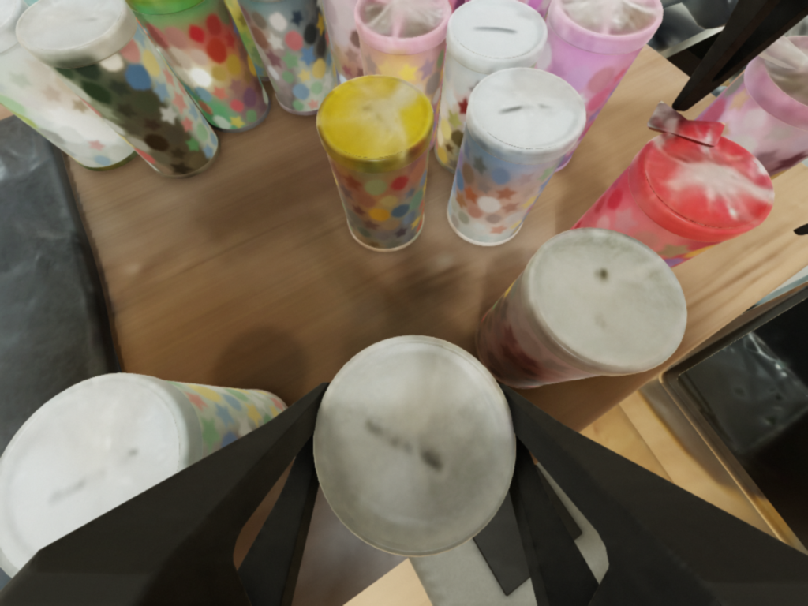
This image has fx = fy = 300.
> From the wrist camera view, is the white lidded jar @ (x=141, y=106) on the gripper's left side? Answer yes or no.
Yes
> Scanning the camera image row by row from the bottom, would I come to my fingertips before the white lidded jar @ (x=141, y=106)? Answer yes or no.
Yes
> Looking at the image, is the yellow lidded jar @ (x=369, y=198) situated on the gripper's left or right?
left
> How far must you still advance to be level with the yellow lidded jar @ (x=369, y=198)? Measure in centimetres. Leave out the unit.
9.8
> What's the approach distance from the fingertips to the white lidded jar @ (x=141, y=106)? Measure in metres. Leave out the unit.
0.152
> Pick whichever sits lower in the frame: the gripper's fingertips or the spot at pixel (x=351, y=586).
The spot at pixel (x=351, y=586)
